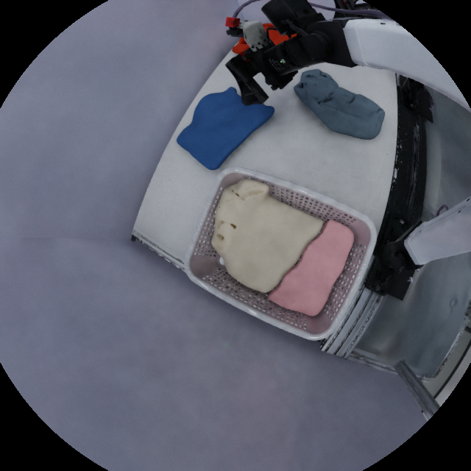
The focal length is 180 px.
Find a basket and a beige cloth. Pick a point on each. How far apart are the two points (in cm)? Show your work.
Basket: pixel (191, 263), depth ≈ 40.3 cm
Beige cloth: pixel (271, 238), depth ≈ 40.0 cm
Gap across the image ≈ 18.6 cm
Depth gap = 40.3 - 40.0 = 0.3 cm
Total distance = √(gap across the image² + depth gap²) = √(18.6² + 0.3²) = 18.6 cm
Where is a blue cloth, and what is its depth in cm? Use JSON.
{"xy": [213, 133], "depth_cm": 47.1}
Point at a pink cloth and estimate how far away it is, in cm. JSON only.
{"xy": [294, 288], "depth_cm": 37.5}
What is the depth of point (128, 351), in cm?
20.1
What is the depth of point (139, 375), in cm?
17.0
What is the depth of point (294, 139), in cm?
43.9
